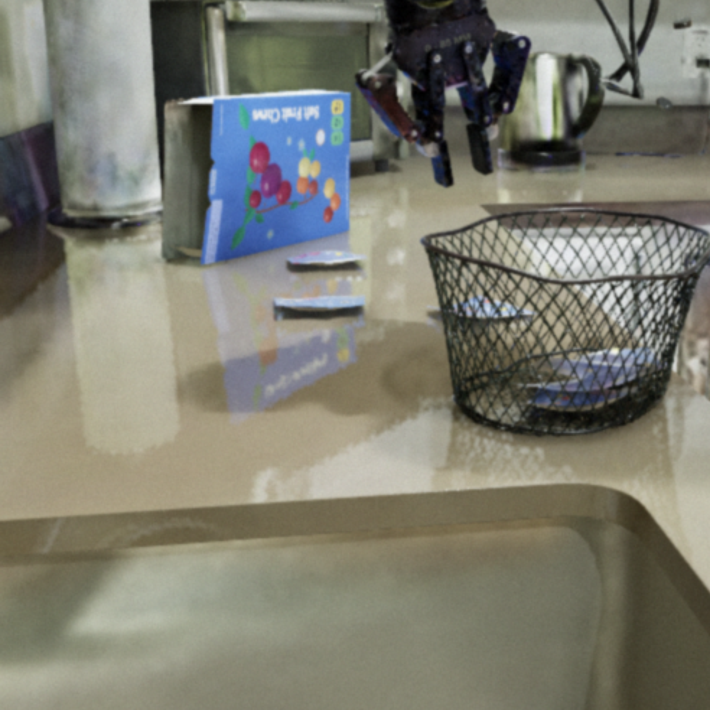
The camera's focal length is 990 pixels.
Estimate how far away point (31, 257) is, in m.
1.06
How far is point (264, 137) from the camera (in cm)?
105.1
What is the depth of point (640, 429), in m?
0.60
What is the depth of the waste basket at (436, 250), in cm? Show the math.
True span ≈ 14.7 cm
Opposite edges: (444, 331), (688, 312)
Span in the image = sqrt((688 - 444)^2 + (331 - 312)^2) = 245 px
Distance from the camera = focal length * true span / span in the image = 990 * 14.7 / 245 = 59.4 cm
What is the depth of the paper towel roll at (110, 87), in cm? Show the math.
True span ≈ 12.3 cm
Opposite edges: (50, 92), (154, 85)
Span in the image = sqrt((154 - 50)^2 + (92 - 85)^2) = 104 px
Distance from the camera = focal length * true span / span in the image = 990 * 12.3 / 104 = 117.1 cm
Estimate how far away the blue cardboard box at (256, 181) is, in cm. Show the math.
True span ≈ 17.2 cm
Opposite edges: (256, 94), (256, 253)
Span in the image = 253 - 94 = 159 px
Distance from the camera = focal length * true span / span in the image = 990 * 17.2 / 159 = 107.1 cm
